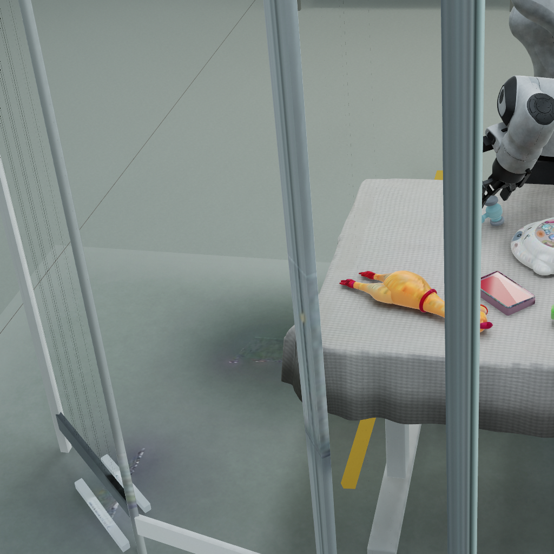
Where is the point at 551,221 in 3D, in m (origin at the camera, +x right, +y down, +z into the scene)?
(0.624, -0.128, 2.383)

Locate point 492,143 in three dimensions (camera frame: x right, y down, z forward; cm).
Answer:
(47.7, -29.6, 231.4)

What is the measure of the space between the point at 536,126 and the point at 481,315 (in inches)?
16.19

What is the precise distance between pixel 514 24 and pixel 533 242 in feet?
2.045

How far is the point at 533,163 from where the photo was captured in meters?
2.274

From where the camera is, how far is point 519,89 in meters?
2.228

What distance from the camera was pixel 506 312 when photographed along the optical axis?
2.174 m

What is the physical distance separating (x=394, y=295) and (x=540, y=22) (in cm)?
67.3

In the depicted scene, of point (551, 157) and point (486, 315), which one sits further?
point (551, 157)

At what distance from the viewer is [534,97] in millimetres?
2173

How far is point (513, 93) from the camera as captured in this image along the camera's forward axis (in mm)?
2230

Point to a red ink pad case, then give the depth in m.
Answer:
[499,294], 2.207 m

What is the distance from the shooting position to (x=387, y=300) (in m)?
2.213

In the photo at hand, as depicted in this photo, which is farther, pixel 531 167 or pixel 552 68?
pixel 552 68

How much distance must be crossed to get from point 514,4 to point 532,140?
308mm

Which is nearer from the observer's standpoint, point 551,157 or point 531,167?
point 531,167

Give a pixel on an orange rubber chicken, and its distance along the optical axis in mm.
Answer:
[419,289], 2188 mm

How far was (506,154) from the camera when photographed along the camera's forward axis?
226.4cm

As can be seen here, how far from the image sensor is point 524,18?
2.582m
